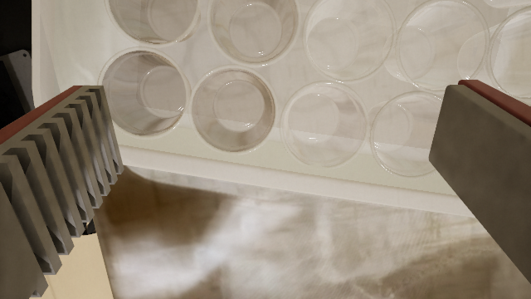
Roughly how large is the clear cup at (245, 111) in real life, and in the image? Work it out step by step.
Physical span ~ 4.4 cm
Endpoints: (188, 102), (278, 116)
Span in the image = sqrt((278 - 188)**2 + (116 - 102)**2) = 91 px
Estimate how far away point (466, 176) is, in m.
0.064
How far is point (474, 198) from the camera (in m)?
0.062
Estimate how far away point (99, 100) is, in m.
0.069
